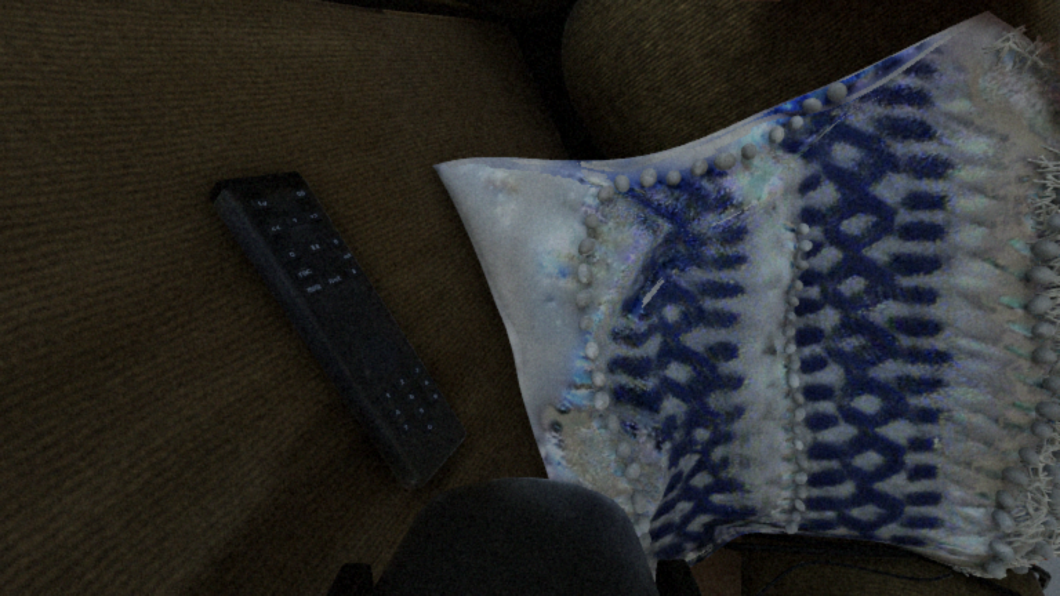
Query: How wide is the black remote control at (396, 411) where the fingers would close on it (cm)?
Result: My estimate is 4.4 centimeters.
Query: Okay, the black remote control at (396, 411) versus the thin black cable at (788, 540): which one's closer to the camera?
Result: The black remote control, I think.
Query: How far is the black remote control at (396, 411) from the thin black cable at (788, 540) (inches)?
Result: Somewhere around 13.5 inches.
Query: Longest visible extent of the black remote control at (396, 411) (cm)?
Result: I make the black remote control at (396, 411) about 17.7 centimeters.
